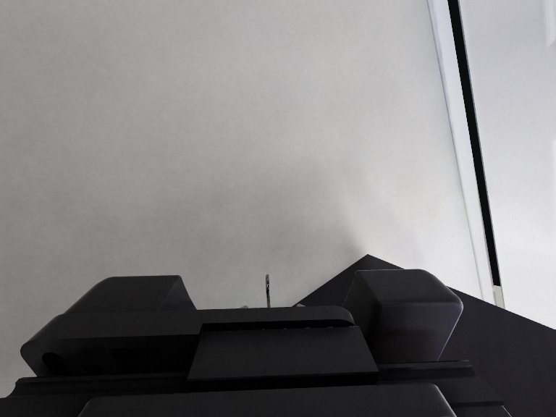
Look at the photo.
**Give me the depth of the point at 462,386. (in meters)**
0.033 metres

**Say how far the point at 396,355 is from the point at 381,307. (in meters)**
0.018 metres

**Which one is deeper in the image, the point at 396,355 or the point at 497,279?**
the point at 497,279

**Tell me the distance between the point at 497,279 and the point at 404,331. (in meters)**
0.869 metres

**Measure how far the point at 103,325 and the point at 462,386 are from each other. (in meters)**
0.063 metres

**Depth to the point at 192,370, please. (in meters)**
0.030 metres

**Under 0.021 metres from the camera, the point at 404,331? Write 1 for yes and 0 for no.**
0

